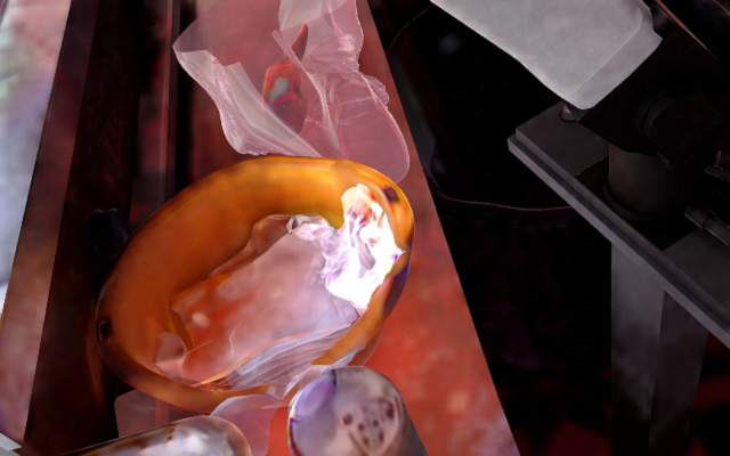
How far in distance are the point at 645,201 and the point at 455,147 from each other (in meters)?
0.897

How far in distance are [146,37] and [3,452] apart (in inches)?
23.09

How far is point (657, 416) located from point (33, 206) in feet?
1.785

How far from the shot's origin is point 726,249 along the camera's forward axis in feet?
1.373

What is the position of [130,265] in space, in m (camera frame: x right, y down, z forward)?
(-0.183, 0.029, 0.563)

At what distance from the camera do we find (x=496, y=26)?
314mm

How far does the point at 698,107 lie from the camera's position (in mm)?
347

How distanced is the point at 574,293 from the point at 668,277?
2.194ft

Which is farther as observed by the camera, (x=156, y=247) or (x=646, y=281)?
(x=156, y=247)

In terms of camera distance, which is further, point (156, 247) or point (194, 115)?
point (194, 115)

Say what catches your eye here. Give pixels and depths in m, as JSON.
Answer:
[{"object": "crumpled plastic bags", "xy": [354, 271], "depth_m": 0.525}]

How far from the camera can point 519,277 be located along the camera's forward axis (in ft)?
3.507

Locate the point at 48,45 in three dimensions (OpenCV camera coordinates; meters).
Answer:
(-0.271, -0.157, 0.620)

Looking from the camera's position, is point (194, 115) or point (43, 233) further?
point (194, 115)

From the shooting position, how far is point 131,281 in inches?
22.08

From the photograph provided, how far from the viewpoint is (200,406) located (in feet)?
1.512

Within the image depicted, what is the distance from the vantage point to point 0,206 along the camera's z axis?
0.492 m

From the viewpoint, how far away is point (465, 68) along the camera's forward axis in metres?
1.340
